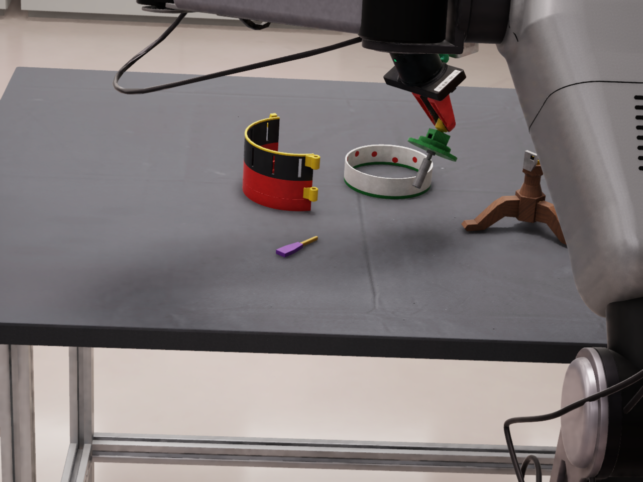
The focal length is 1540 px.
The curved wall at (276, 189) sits 2.13 metres from the camera.
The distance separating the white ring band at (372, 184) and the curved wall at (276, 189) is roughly 0.15 metres.
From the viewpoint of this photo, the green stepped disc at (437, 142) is 2.02 metres away.
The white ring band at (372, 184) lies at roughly 2.20 metres from the camera.
